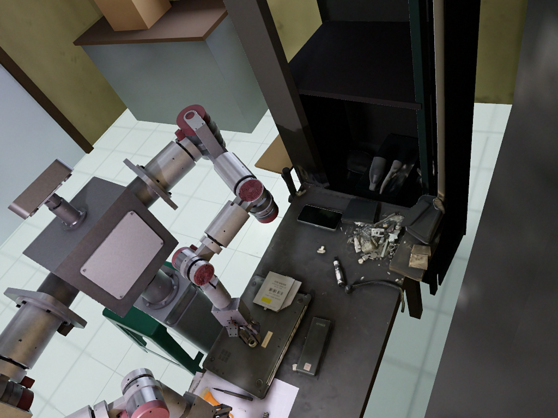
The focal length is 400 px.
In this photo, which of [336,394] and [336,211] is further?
[336,211]

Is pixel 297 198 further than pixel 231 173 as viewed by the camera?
Yes

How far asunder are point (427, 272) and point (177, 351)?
4.068 feet

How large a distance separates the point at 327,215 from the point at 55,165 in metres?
0.898

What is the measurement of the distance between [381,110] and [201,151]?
2.818ft

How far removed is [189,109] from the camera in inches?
46.51

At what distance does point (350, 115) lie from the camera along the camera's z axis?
1.825m

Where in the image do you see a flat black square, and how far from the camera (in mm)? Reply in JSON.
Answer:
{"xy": [358, 214], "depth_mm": 1411}

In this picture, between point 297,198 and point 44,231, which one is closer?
point 44,231

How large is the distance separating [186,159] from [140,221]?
224 mm

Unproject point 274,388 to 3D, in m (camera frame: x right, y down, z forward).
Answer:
(-0.012, 0.528, 1.159)

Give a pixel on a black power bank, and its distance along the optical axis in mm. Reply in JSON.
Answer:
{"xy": [308, 365], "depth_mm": 1153}

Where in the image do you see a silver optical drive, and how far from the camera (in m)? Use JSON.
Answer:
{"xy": [281, 296], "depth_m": 1.299}

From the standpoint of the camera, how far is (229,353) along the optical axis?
1248 mm

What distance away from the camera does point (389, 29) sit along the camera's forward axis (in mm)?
1318

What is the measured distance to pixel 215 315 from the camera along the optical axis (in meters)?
1.100

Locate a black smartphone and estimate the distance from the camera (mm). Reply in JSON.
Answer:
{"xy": [308, 215], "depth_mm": 1494}

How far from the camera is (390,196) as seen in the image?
154.5 centimetres

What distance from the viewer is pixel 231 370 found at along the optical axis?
3.973ft

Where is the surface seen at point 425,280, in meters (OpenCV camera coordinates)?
(0.680, 0.333, 1.839)

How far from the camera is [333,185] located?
181.3 cm
